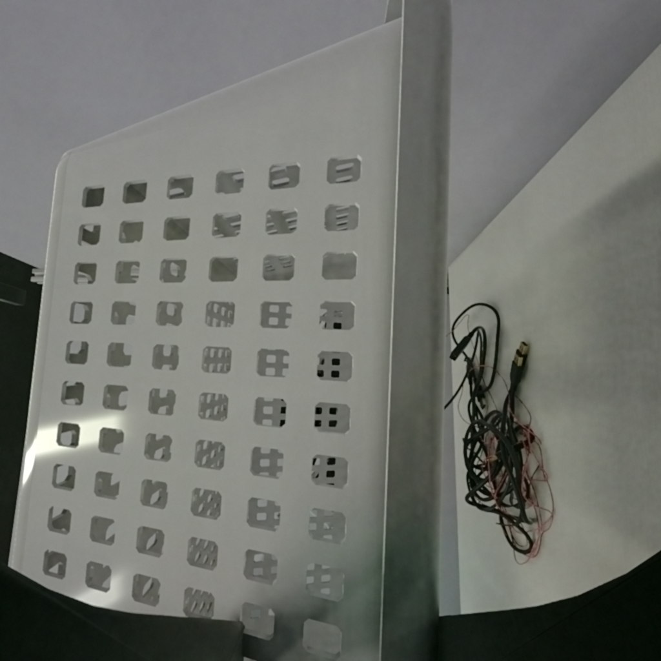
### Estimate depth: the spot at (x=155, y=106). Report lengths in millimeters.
354 mm

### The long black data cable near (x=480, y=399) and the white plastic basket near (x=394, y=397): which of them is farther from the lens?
the long black data cable

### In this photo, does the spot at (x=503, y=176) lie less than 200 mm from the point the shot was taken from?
no

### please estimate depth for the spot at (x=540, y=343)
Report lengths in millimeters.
436 mm

